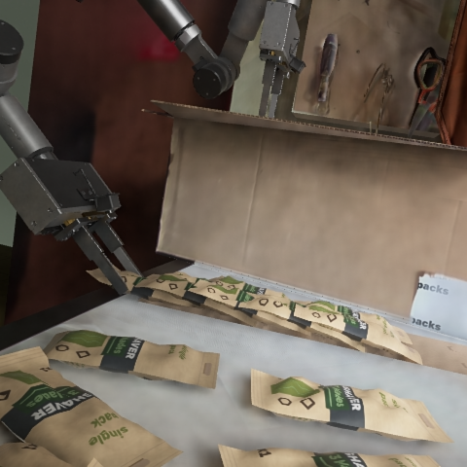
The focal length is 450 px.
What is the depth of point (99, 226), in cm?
60.7
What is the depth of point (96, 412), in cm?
27.5
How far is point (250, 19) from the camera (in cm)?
88.1
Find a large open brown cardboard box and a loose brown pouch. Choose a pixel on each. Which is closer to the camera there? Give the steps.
Large open brown cardboard box: pixel (304, 218), depth ≈ 72.2 cm
Loose brown pouch: pixel (108, 355), depth ≈ 36.6 cm
Comparison: 36.6 < 72.2
Closer to the camera: loose brown pouch
